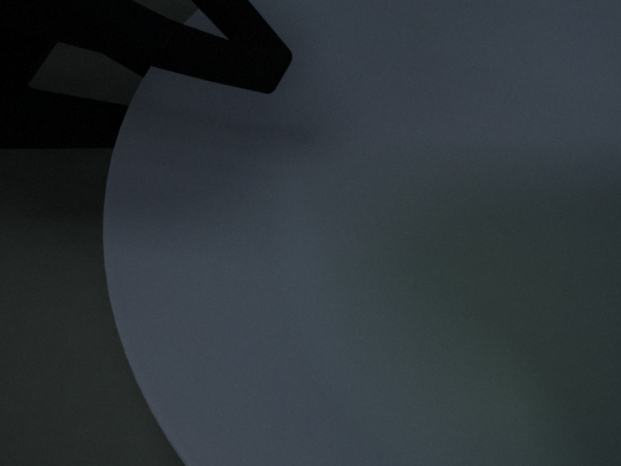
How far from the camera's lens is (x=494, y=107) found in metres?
0.593

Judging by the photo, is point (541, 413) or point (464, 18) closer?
point (541, 413)

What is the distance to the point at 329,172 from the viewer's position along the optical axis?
0.568 m

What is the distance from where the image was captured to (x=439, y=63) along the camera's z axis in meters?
0.601

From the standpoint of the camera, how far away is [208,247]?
542mm

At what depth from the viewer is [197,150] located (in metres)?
0.562

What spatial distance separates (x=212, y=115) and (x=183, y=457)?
11.3cm

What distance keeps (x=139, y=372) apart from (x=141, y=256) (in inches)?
1.45

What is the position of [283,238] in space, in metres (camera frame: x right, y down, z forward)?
(-0.007, 0.001, 0.551)

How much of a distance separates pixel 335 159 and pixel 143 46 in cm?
6.5

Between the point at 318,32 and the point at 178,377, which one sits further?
the point at 318,32

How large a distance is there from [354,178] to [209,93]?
1.77 inches

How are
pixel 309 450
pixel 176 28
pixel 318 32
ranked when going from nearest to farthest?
pixel 309 450, pixel 176 28, pixel 318 32

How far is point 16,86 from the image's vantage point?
56.3cm

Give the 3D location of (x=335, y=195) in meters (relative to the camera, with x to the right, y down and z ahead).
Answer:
(0.007, -0.010, 0.564)

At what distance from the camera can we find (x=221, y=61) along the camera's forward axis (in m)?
0.544

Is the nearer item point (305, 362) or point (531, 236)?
point (305, 362)

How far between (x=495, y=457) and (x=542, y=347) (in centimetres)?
3.7

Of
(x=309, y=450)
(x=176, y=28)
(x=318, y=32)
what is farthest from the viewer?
(x=318, y=32)

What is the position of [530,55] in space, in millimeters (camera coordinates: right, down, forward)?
(61, -49, 608)

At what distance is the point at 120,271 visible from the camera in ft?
1.728

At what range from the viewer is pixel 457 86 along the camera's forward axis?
596 millimetres

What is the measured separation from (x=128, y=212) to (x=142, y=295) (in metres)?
0.026
